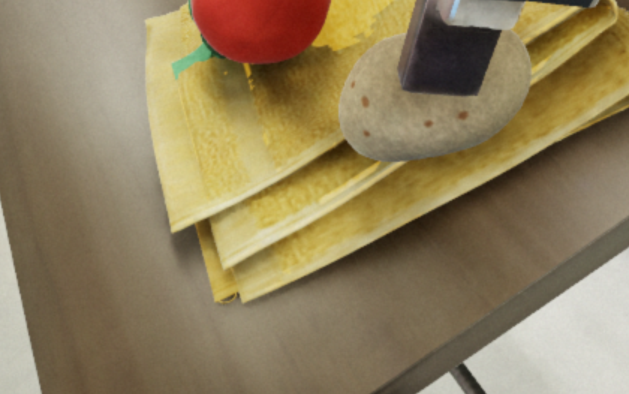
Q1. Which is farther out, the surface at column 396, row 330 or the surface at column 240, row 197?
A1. Farther: the surface at column 240, row 197

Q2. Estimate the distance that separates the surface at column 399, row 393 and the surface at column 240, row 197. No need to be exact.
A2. I'd say 0.09 m.

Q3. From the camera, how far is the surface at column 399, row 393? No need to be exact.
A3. It's about 0.24 m away.

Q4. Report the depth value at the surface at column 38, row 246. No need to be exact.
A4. The camera is 0.33 m from the surface at column 38, row 246.

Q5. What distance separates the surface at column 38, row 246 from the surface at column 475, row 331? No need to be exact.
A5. They're about 0.20 m apart.

